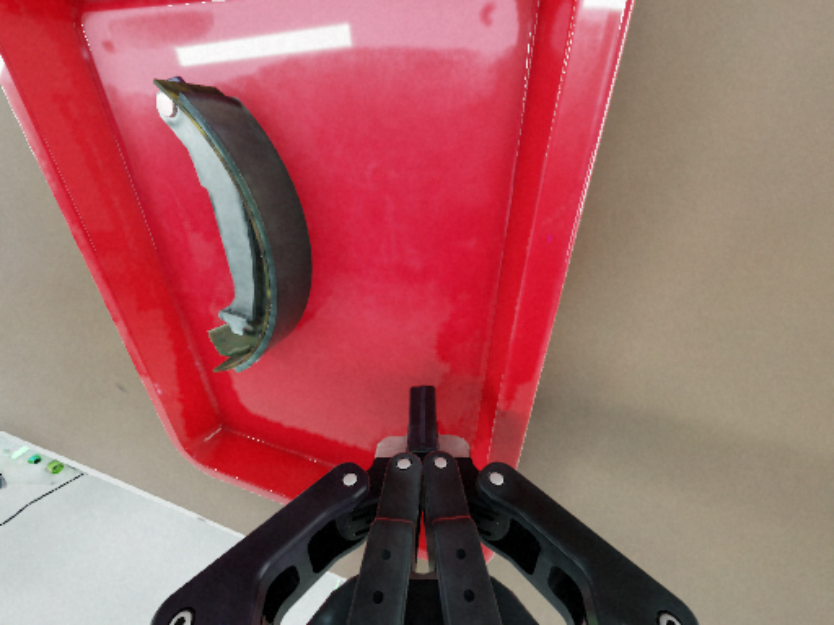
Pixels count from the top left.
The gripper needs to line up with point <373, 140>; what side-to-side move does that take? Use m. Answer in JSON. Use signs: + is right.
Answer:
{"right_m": -0.021}
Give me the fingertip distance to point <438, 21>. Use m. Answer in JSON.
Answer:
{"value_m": 0.150}
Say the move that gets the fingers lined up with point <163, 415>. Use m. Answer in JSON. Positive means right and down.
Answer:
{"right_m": -0.197, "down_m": 0.080}
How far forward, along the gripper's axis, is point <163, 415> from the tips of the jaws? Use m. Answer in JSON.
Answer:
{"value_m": 0.073}
